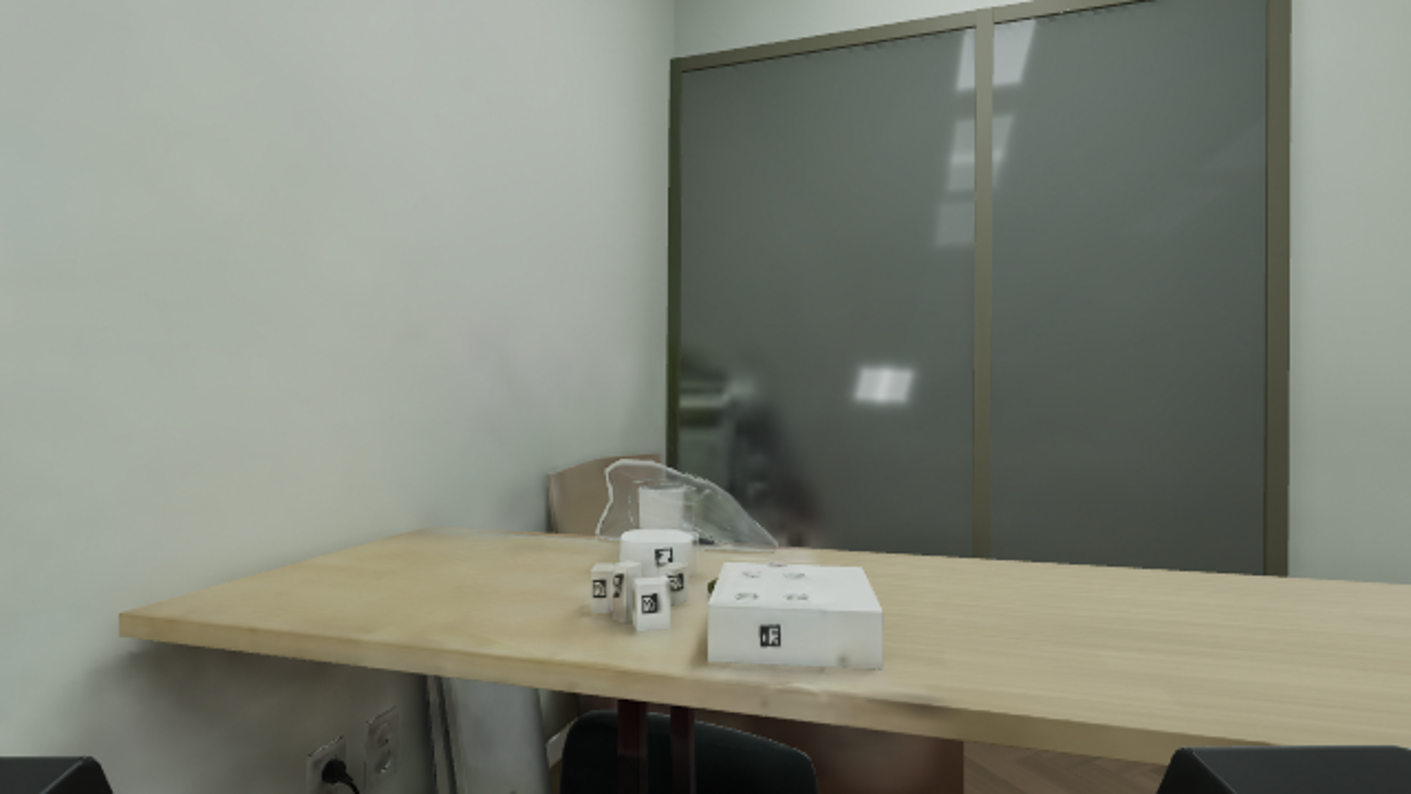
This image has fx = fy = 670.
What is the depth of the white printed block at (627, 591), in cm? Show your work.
True span ≈ 6.7 cm
Opposite edges: (627, 560), (627, 621)
Apparent span = 621 - 560 = 61 px
Depth = focal length × true span / apparent span = 670 × 6.7 / 61 = 73.6 cm
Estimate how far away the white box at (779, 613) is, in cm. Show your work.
True span ≈ 16.3 cm
Opposite edges: (707, 610), (883, 618)
Apparent span = √((883 - 707)² + (618 - 610)²) = 176 px
Depth = focal length × true span / apparent span = 670 × 16.3 / 176 = 62.1 cm
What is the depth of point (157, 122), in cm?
84.3
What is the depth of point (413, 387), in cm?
125.2
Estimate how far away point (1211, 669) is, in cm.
62.4
